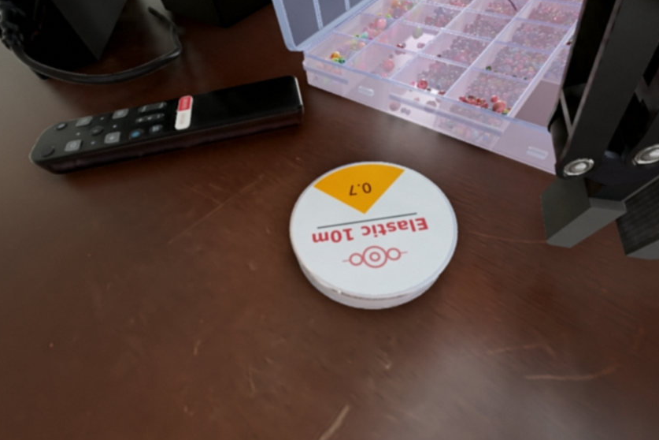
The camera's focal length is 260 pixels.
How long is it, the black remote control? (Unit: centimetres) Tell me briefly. Roughly 15.9 cm.
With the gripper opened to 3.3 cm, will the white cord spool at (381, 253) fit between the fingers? No
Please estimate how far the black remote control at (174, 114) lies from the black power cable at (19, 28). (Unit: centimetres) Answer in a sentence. It's about 12.8 cm.
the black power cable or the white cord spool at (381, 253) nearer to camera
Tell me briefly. The white cord spool, it seems.
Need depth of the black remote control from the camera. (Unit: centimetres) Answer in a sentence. The camera is 15.3 cm from the black remote control.
